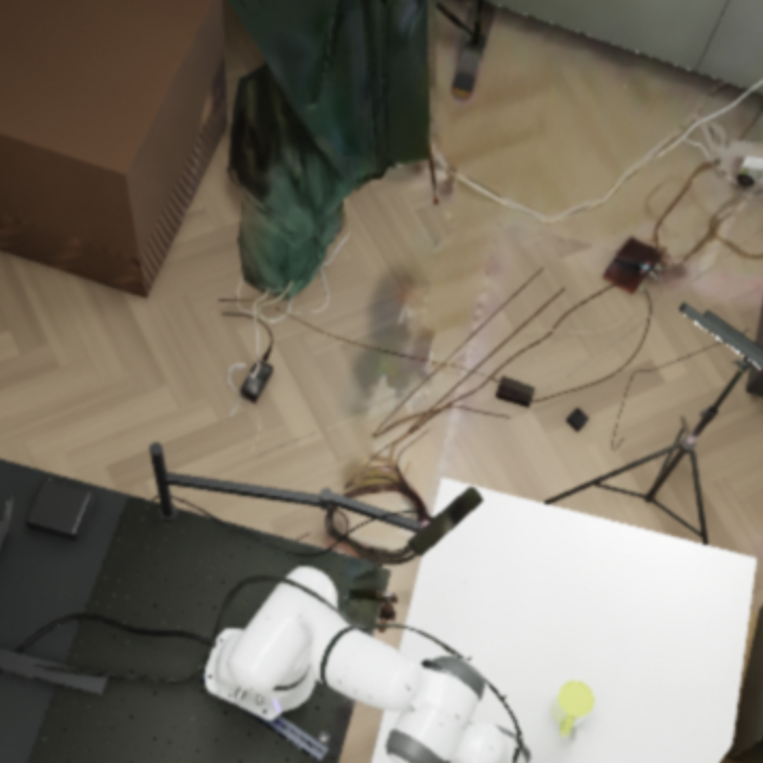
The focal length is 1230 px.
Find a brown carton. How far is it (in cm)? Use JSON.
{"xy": [125, 176], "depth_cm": 335.2}
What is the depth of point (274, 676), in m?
2.174
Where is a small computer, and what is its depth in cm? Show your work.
Pixel: (48, 509)
Opposite edges: (32, 501), (87, 518)
Span in pixels = sqrt((87 - 32)**2 + (518 - 501)**2) = 58 px
Actual span ~ 12.3 cm
Distance from the camera = focal length * actual span / span in pixels = 1230 * 12.3 / 58 = 260.8 cm
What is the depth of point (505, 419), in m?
3.913
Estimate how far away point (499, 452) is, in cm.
386.8
